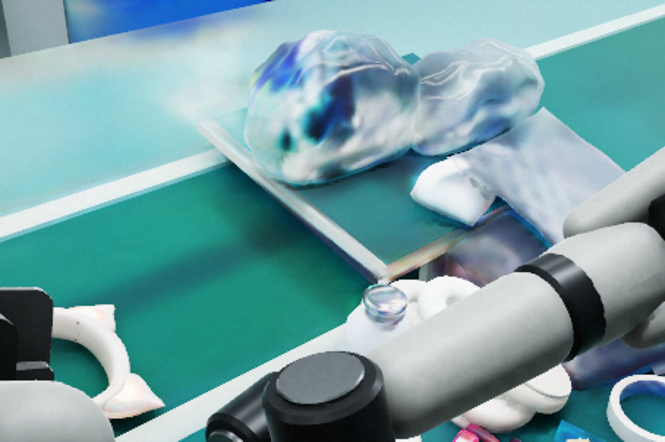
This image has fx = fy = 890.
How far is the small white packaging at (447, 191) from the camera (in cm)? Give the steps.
True size ~ 8.5 cm
Endpoints: (423, 172), (480, 217)
Size in the image = sqrt((480 - 423)**2 + (217 - 172)**2) = 73 px
Distance from the camera = focal length * true size / size in the image = 890 * 8.5 / 73 = 103.6 cm
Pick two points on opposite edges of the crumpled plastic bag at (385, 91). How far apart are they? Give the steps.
True size ~ 40.3 cm
Endpoints: (244, 123), (534, 58)
Size in the image = sqrt((534 - 244)**2 + (123 - 58)**2) = 297 px
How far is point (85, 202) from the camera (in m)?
1.140
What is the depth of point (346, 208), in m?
1.046
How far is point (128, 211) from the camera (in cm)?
114.0
